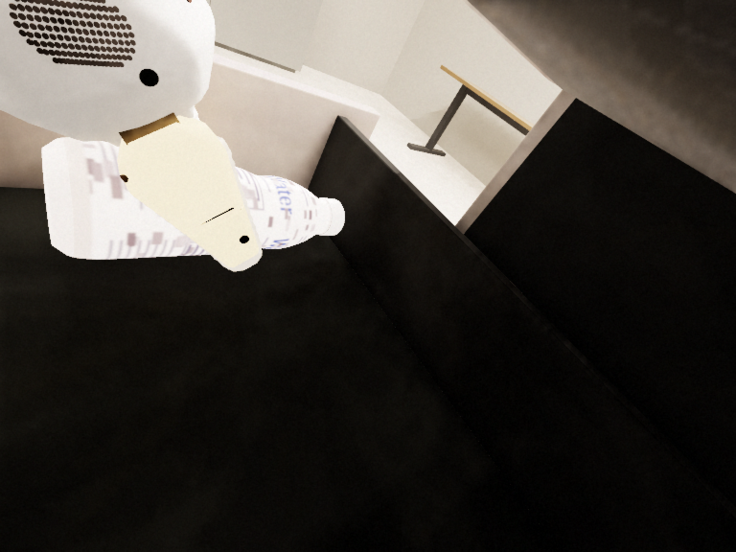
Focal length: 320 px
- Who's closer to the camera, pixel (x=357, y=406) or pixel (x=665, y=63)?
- Pixel (x=665, y=63)
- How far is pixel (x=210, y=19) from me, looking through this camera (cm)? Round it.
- 14 centimetres
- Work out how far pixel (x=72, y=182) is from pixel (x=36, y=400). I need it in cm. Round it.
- 10 centimetres
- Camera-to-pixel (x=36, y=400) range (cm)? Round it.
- 15 centimetres
